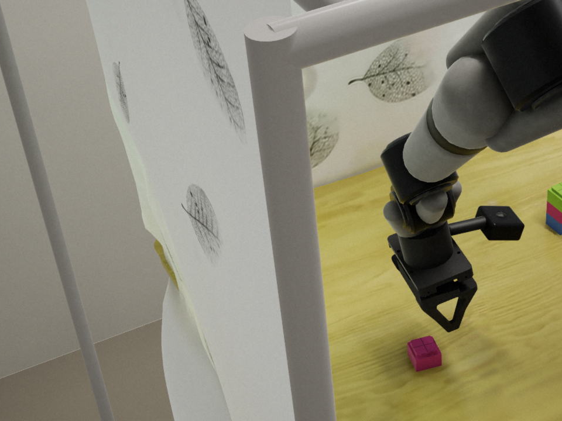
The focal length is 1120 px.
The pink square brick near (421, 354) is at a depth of 1.30 m.
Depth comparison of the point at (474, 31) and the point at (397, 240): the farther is the point at (397, 240).
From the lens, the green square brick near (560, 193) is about 1.46 m away.
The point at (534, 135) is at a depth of 0.87 m.
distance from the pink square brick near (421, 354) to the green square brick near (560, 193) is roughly 0.32 m
